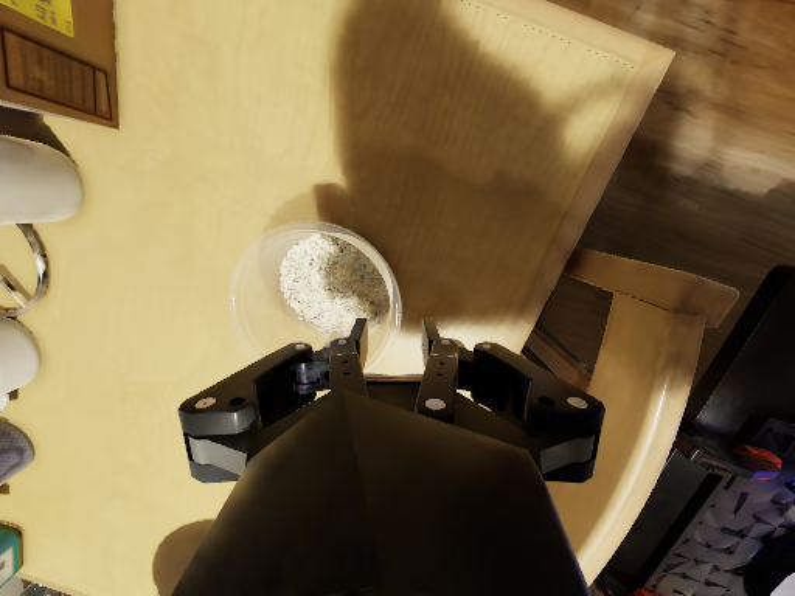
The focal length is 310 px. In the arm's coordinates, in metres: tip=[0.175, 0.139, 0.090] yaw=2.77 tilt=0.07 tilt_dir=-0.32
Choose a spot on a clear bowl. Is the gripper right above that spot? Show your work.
Clear bowl: pixel (258, 273)
Spot straight below the gripper: (400, 309)
Offset right in the picture ≈ -0.123 m
Offset up in the picture ≈ 0.022 m
Picture right, in the arm's axes = (cos(yaw), sin(yaw)) = (cos(2.77), sin(2.77)) = (-0.932, 0.363)
Picture up, in the arm's axes = (-sin(yaw), cos(yaw)) = (-0.363, -0.932)
Move = offset right · picture right + offset up · picture up = -0.123 · (-0.932, 0.363) + 0.022 · (-0.363, -0.932) = (0.107, -0.065) m
Goal = tip + move = (0.175, 0.139) + (0.107, -0.065) = (0.282, 0.074) m
Length of the move = √(0.107² + (-0.065)²) = 0.125 m
Lined up (within 0.02 m)? 0.125 ≥ 0.02, so no
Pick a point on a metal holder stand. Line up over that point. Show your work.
Metal holder stand: pixel (22, 227)
Spot straight below the gripper: (400, 309)
Offset right in the picture ≈ -0.390 m
Offset up in the picture ≈ 0.059 m
Picture right, in the arm's axes = (cos(yaw), sin(yaw)) = (cos(2.77), sin(2.77)) = (-0.932, 0.363)
Picture up, in the arm's axes = (-sin(yaw), cos(yaw)) = (-0.363, -0.932)
Move = offset right · picture right + offset up · picture up = -0.390 · (-0.932, 0.363) + 0.059 · (-0.363, -0.932) = (0.342, -0.197) m
Goal = tip + move = (0.175, 0.139) + (0.342, -0.197) = (0.517, -0.058) m
Length of the move = √(0.342² + (-0.197)²) = 0.395 m
Already lined up (within 0.02 m)? 0.395 ≥ 0.02, so no
